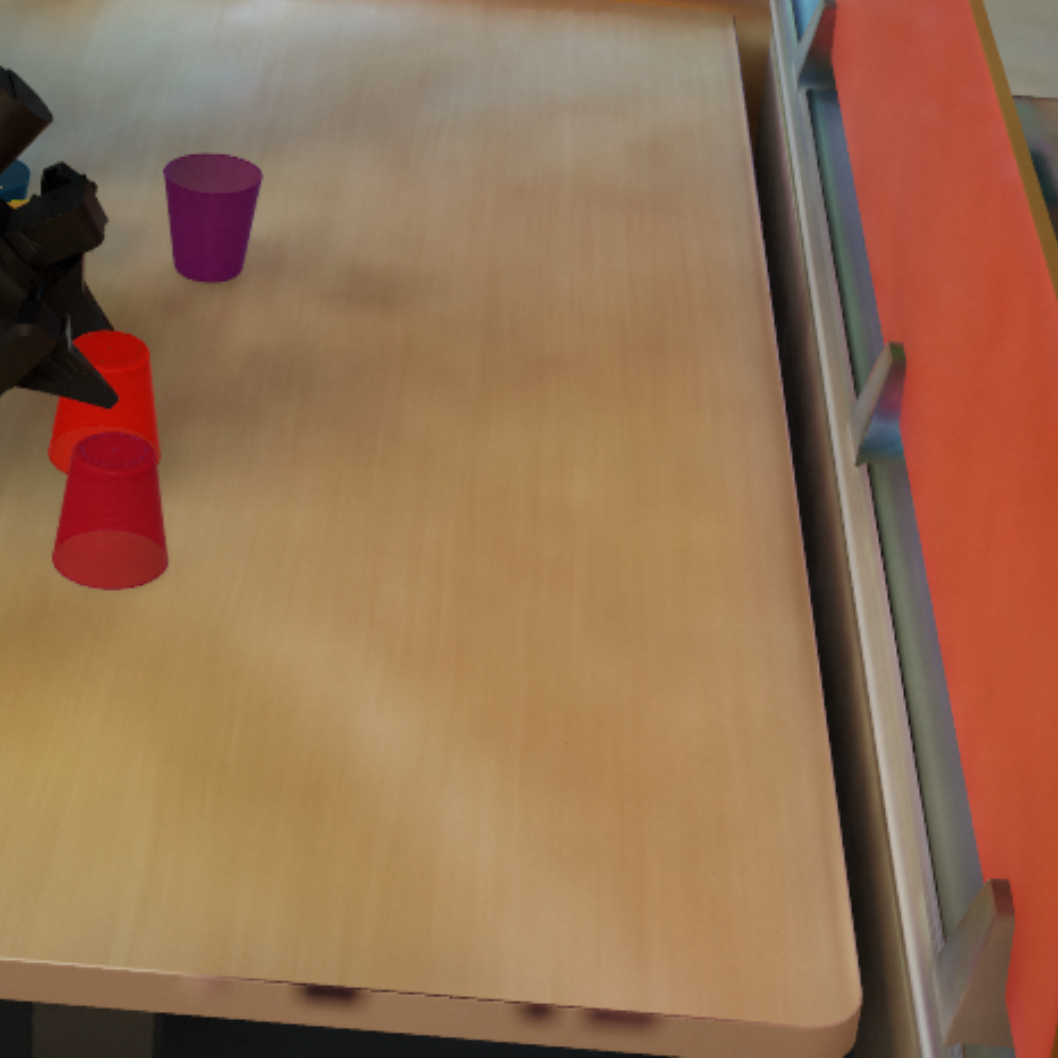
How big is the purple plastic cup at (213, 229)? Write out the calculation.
Real size ≈ 10.5 cm
Edges: (213, 154), (213, 283)
Size in the image = 283 - 154 = 129 px
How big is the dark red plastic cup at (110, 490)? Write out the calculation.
Real size ≈ 10.3 cm
Edges: (110, 431), (110, 589)
Size in the image = 589 - 431 = 158 px
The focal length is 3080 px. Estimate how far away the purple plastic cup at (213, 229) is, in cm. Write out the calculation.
Depth = focal length * real size / size in the image = 3080 * 10.5 / 129 = 250.7 cm
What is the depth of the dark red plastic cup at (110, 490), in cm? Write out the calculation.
Depth = focal length * real size / size in the image = 3080 * 10.3 / 158 = 200.8 cm
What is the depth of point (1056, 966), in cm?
144.6
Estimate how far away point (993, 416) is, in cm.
173.8
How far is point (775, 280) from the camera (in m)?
2.75
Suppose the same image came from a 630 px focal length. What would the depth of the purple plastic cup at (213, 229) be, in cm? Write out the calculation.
Depth = focal length * real size / size in the image = 630 * 10.5 / 129 = 51.3 cm
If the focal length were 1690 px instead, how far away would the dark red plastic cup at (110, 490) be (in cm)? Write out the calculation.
Depth = focal length * real size / size in the image = 1690 * 10.3 / 158 = 110.2 cm
